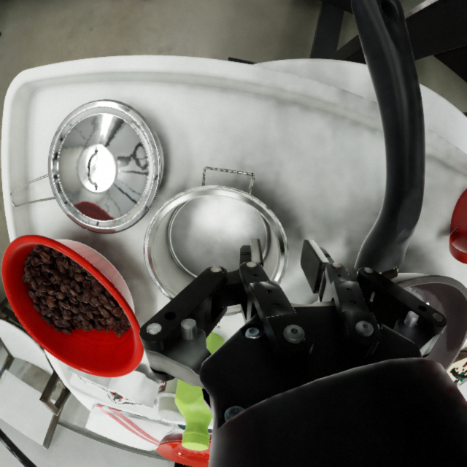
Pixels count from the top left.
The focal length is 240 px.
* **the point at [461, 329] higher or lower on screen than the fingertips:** lower
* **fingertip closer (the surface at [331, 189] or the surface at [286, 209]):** the surface at [286, 209]
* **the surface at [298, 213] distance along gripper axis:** 2.7 centimeters
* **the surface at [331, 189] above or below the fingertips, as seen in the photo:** above
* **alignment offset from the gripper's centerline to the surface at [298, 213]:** right: 1.8 centimeters; up: 2.1 centimeters
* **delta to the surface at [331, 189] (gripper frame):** right: 4.4 centimeters; up: 4.2 centimeters; forward: 2.7 centimeters
